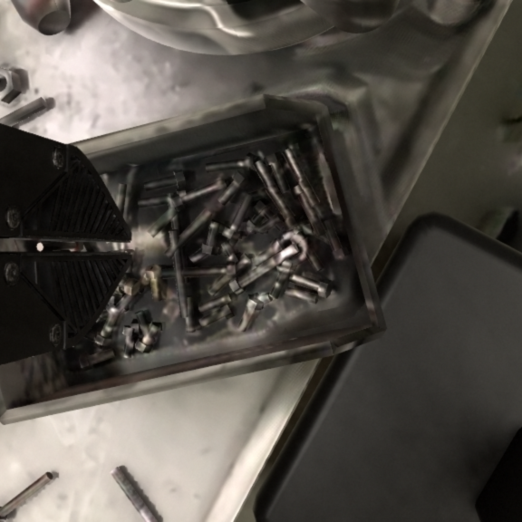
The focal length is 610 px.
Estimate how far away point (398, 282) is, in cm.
91.4
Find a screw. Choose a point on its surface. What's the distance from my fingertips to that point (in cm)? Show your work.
Where the fingertips would meet: at (92, 246), depth ≈ 20.2 cm
Screw: at (237, 283), depth ≈ 26.4 cm
Forward = object depth - fingertip depth = 26.4 - 20.2 = 6.2 cm
Right of the fingertips ≈ 4.3 cm
Down from the fingertips ≈ 1.4 cm
Total distance = √(forward² + right² + down²) = √(6.2² + 4.3² + 1.4²) = 7.7 cm
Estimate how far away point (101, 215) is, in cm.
18.1
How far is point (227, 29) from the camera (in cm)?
20.3
